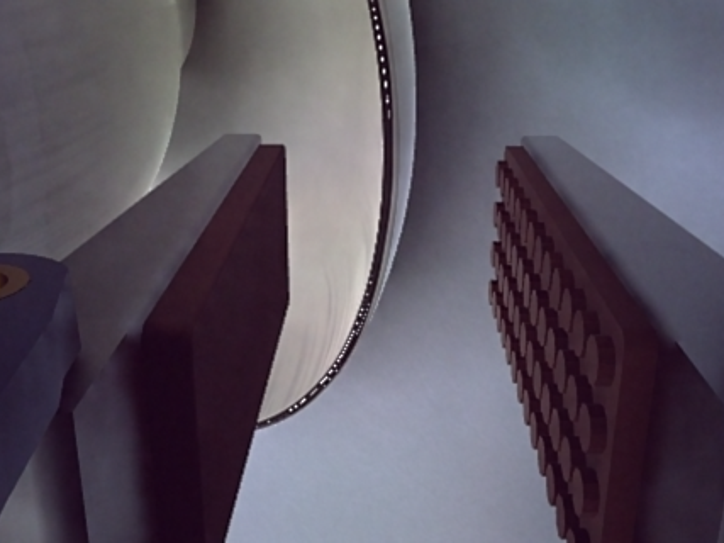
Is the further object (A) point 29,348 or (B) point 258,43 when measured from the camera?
(B) point 258,43

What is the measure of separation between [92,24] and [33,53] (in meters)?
0.011

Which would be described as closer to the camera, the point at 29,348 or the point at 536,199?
the point at 29,348

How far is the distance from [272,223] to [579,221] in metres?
0.032

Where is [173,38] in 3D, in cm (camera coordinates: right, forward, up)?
(-3.1, 14.3, 3.9)

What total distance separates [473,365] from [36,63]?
0.349 feet

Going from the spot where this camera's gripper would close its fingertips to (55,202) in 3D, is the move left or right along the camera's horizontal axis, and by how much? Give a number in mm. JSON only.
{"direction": "left", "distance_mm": 47}

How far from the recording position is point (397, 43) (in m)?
0.116

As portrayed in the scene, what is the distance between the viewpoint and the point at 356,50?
0.491 ft

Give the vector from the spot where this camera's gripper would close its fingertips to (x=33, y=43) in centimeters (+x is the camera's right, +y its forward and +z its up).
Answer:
(-4.6, 0.9, 2.5)

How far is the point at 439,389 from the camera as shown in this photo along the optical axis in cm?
19.1

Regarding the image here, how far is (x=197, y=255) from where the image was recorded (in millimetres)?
63

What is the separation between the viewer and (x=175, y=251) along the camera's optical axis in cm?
6.1

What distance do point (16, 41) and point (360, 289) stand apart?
0.226 feet

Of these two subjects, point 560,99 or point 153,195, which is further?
point 560,99

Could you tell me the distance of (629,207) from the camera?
0.072 meters

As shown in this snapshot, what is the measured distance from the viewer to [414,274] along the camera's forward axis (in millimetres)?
180

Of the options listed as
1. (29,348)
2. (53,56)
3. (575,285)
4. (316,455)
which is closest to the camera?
(29,348)

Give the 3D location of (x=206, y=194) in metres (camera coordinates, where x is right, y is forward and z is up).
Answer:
(-0.014, 0.075, 0.007)

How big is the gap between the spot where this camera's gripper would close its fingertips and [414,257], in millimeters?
76

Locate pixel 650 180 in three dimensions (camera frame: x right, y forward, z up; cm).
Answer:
(4.6, 13.9, 1.4)

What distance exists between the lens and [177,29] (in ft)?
0.478

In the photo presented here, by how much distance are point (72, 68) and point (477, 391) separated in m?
0.107

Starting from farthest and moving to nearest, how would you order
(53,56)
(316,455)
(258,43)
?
(316,455) → (258,43) → (53,56)

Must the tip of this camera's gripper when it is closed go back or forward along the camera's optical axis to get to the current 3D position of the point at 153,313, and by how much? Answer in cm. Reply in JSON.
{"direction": "back", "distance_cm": 4.9}

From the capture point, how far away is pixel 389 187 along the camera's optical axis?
123mm

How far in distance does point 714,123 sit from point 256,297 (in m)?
0.083
